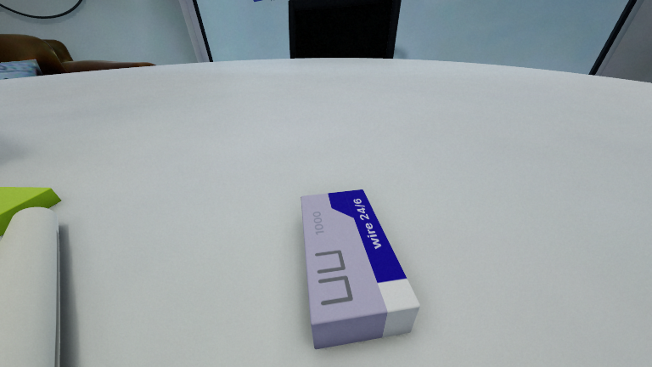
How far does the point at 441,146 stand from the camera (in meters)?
0.16

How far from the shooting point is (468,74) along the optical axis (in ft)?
1.41

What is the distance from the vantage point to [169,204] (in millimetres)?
116

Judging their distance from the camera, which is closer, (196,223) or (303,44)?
(196,223)

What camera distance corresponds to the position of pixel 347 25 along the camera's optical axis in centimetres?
93.6

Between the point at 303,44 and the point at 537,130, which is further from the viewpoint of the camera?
the point at 303,44

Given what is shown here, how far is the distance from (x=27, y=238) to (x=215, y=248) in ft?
0.20

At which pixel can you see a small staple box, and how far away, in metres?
[350,296], 0.057 metres

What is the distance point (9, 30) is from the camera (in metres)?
1.18

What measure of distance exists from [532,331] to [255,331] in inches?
3.01

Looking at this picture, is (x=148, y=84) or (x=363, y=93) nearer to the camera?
(x=363, y=93)

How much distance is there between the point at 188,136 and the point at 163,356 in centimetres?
18.3

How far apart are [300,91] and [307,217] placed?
1.021ft

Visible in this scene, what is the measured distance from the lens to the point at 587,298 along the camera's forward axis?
68 mm

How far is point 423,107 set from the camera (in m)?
0.25

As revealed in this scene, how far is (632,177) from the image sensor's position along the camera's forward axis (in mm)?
121

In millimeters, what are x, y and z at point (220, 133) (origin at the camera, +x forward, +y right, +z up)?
(201, -95, 45)

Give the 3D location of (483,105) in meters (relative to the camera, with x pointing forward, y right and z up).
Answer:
(0.246, 0.173, 0.085)
